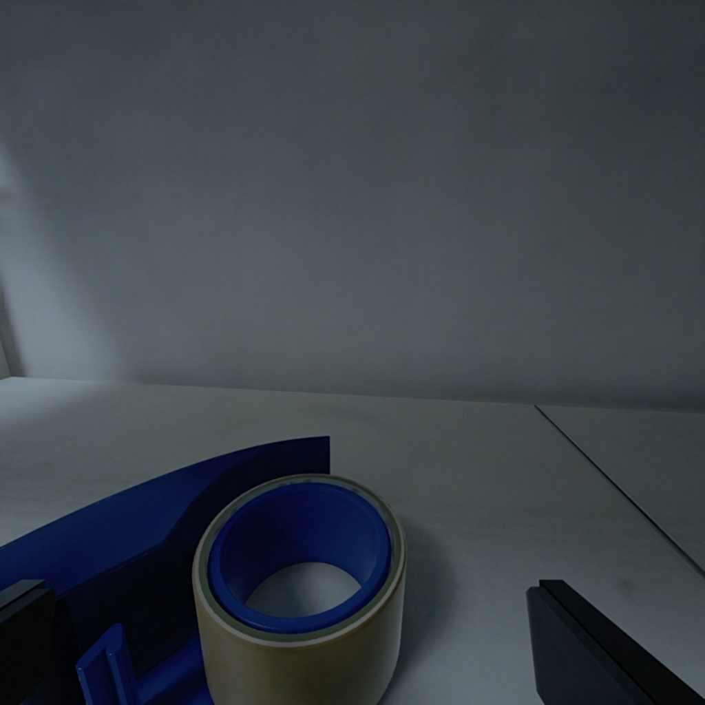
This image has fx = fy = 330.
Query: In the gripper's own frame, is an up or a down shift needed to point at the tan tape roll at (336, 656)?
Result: Down
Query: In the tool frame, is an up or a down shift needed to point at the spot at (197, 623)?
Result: Down
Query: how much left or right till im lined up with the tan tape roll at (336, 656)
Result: Right: 0.2 inches
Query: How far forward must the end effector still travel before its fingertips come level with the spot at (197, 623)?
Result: 3.9 inches
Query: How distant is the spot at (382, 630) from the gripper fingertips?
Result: 3.0 inches
